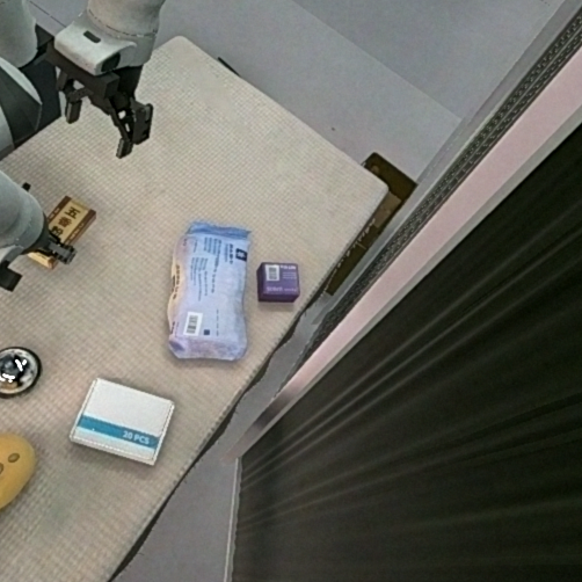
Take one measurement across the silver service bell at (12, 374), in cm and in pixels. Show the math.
Physical size ≈ 8.0 cm
Edges: (12, 346), (12, 399)
Size in pixels = 399 - 346 = 53 px
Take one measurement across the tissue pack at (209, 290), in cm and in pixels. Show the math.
Physical size ≈ 12.3 cm
Edges: (171, 289), (244, 292)
Size in pixels = sqrt((244 - 171)^2 + (292 - 289)^2) = 73 px
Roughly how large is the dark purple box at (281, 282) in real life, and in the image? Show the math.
Physical size ≈ 7.6 cm
Edges: (257, 282), (298, 282)
Size in pixels = 298 - 257 = 41 px
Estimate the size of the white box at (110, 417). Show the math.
Physical size ≈ 12.9 cm
Edges: (81, 408), (164, 434)
Size in pixels = sqrt((164 - 81)^2 + (434 - 408)^2) = 87 px
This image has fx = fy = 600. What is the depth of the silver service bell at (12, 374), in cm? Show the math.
Distance = focal length * physical size / size in pixels = 600 * 8.0 / 53 = 90.6 cm
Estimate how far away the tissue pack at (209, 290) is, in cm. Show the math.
Distance = focal length * physical size / size in pixels = 600 * 12.3 / 73 = 101.1 cm
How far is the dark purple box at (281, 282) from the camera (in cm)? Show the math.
Distance = focal length * physical size / size in pixels = 600 * 7.6 / 41 = 111.2 cm
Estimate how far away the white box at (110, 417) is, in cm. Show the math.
Distance = focal length * physical size / size in pixels = 600 * 12.9 / 87 = 89.0 cm
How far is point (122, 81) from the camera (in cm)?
80.7
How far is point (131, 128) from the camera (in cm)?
88.3
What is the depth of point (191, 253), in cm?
104.6
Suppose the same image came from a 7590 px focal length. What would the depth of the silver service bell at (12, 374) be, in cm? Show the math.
Distance = focal length * physical size / size in pixels = 7590 * 8.0 / 53 = 1145.7 cm
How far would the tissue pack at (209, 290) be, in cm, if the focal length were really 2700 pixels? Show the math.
Distance = focal length * physical size / size in pixels = 2700 * 12.3 / 73 = 454.9 cm
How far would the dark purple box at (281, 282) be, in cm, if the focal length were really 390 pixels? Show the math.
Distance = focal length * physical size / size in pixels = 390 * 7.6 / 41 = 72.3 cm
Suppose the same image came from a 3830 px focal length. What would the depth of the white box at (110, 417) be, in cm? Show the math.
Distance = focal length * physical size / size in pixels = 3830 * 12.9 / 87 = 567.9 cm
